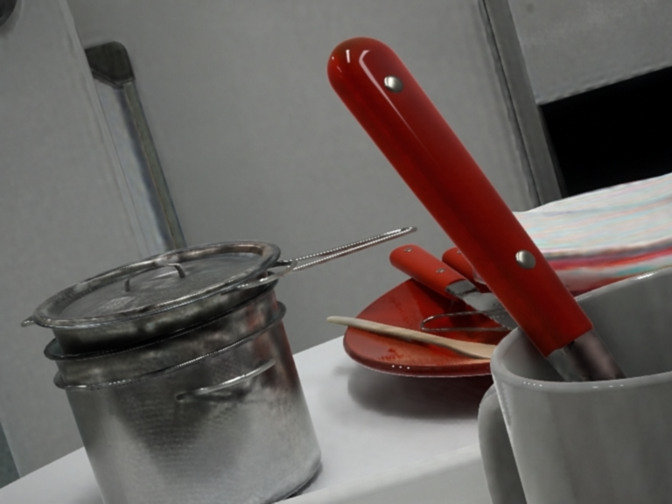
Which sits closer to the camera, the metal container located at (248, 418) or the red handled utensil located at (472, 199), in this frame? The red handled utensil
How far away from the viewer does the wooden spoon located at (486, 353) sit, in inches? Approx. 27.1 inches
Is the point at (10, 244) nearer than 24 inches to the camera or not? Nope
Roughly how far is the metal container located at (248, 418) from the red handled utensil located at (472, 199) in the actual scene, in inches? Approx. 10.3 inches
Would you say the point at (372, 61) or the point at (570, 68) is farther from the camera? The point at (570, 68)
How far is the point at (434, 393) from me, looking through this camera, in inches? Approx. 27.0 inches
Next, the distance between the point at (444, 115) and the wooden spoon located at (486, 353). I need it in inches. Approx. 33.1 inches
